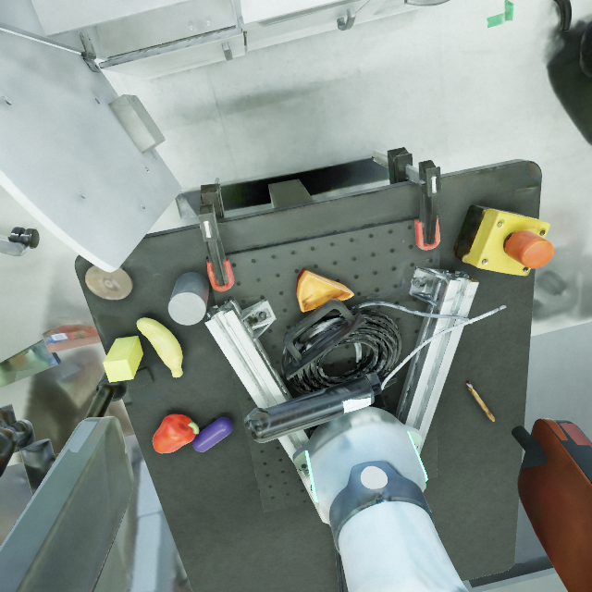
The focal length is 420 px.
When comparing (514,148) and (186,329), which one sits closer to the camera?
(186,329)

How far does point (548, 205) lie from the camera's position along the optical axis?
4.310 ft

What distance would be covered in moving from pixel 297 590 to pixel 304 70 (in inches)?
47.13

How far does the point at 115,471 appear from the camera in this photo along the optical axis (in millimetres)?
82

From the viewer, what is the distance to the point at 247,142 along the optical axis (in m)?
1.150

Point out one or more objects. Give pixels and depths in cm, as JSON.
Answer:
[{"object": "white toy door", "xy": [73, 191], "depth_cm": 40.8}, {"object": "gray cylinder", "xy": [186, 296], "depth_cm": 48.6}, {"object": "long black cylinder", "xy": [273, 425], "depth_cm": 53.5}, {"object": "black clamp", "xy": [426, 173], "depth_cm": 47.4}, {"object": "yellow block", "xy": [115, 366], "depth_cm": 51.8}, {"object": "black angular bracket", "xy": [336, 338], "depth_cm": 52.7}]

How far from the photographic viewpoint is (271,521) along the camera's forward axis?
746 mm

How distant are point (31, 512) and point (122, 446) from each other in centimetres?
2.3

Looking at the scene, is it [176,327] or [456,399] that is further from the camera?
[456,399]

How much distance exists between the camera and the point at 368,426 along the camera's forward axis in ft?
1.810

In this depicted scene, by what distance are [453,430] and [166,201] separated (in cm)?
60.4

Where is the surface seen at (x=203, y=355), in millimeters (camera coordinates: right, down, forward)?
(-130, 84, 594)

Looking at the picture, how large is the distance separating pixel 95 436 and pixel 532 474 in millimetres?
86

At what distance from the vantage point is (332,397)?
0.551 m

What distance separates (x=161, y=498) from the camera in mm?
694

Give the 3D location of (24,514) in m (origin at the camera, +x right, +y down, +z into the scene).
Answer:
(-0.040, 0.033, 0.063)

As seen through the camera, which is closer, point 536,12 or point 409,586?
point 409,586

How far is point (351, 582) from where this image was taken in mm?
422
